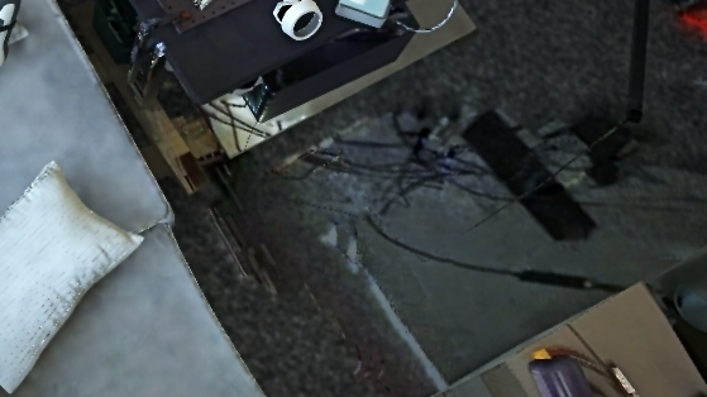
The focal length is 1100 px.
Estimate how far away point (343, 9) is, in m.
2.426
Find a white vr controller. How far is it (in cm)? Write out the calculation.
Location: (291, 14)
Edge pixels: (283, 0), (314, 32)
Apparent size = √((314 - 283)² + (32 - 0)²) = 45 px
Physical size ≈ 9.6 cm
Distance = focal length · physical size / apparent size = 1100 · 9.6 / 45 = 234.7 cm
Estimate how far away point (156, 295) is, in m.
2.447
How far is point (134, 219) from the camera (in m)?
2.523
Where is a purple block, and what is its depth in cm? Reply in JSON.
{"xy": [549, 376], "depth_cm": 228.1}
